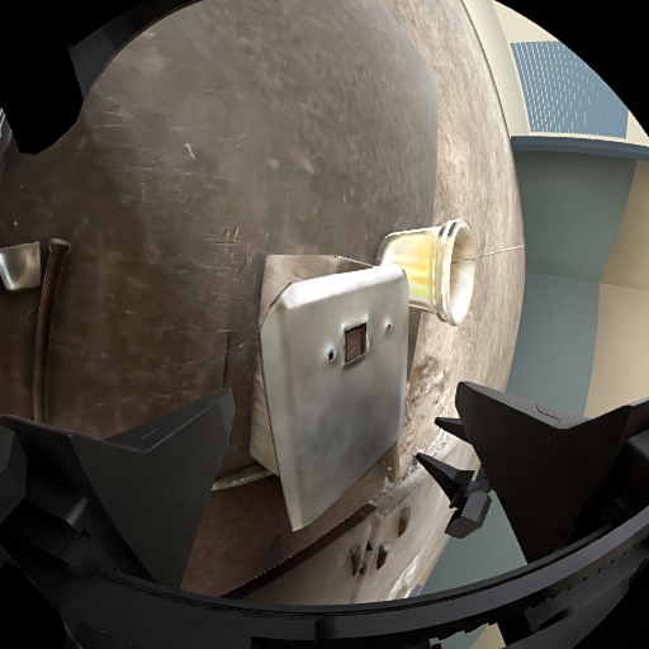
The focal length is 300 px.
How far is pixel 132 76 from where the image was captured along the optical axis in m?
0.105

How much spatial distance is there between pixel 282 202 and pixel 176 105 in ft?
0.336

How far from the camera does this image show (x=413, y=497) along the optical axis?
1.926 ft

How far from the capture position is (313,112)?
0.695 feet

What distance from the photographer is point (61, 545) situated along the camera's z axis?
0.029 meters

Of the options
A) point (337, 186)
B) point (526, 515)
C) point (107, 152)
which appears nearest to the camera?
point (526, 515)

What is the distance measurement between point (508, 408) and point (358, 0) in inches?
17.60

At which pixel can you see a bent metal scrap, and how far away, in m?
(15, 269), 0.086 m

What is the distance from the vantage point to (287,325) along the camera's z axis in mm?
138

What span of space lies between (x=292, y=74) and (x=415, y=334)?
35.8 centimetres

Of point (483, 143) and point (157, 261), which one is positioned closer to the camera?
point (157, 261)

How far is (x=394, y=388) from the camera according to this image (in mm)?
239

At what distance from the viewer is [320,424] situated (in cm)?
17.0

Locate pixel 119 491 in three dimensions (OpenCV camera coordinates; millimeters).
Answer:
(-40, 33, 44)

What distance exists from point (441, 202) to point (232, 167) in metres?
0.496

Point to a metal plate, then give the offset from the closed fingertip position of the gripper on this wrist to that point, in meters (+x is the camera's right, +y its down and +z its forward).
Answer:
(336, 411), offset (-0.001, 0.025, 0.071)

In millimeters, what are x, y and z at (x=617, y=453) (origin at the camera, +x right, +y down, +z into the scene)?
(63, 27, 39)

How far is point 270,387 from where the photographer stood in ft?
0.459

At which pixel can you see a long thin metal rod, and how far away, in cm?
(41, 399), 9.8 cm

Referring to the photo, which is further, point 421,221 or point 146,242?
point 421,221
